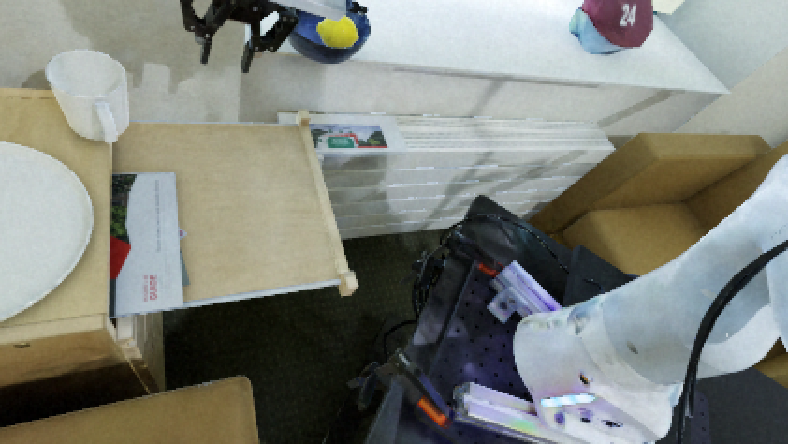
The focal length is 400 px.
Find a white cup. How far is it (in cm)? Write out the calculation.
Location: (87, 105)
Opposite edges: (87, 50), (87, 138)
Size in the image = 138 - 50 = 88 px
Real size ≈ 12.2 cm
Depth = focal length × real size / size in the image = 400 × 12.2 / 88 = 55.5 cm
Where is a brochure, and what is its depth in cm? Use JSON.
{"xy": [137, 251], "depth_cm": 56.3}
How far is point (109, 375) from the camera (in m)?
0.645
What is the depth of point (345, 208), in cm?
114.1
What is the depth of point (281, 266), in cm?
62.5
